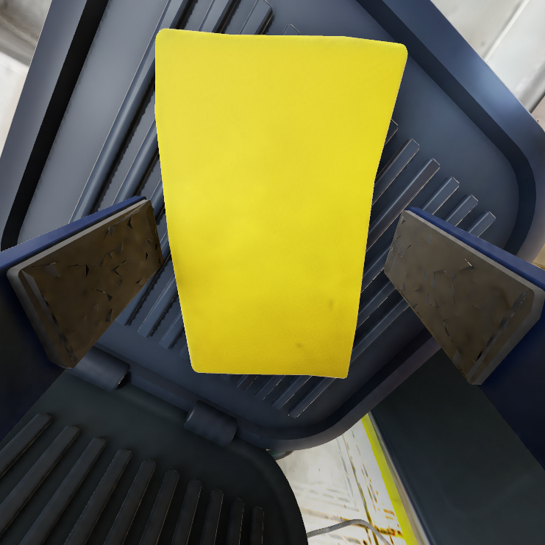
How far away does pixel column 257, row 223 sit from the point where this was shot, in mm? Format: JSON
=> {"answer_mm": 81}
How far away from the viewer does pixel column 469, row 535 sit, in mm? Format: JSON
=> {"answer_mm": 412}
Checking: how far is pixel column 99, row 180 from the yellow sponge at pixel column 262, row 223, in mm? Format: JSON
=> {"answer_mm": 72}
Along the viewing direction, how far away is the yellow sponge at pixel column 262, row 223, in mm? Format: JSON
=> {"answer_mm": 81}
Is pixel column 241, row 293 farther from the camera than pixel column 317, row 401, or is it the other way around? Format: JSON
=> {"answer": "pixel column 317, row 401"}
What's the depth to pixel column 57, row 94, in mm? Format: JSON
=> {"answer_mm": 87}
How far is pixel column 127, row 344 from pixel column 57, row 94, in mm? Format: JSON
=> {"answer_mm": 111}
Which one is less deep in the scene, pixel column 99, row 180 or pixel column 127, row 344? Format: JSON
=> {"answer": "pixel column 99, row 180"}
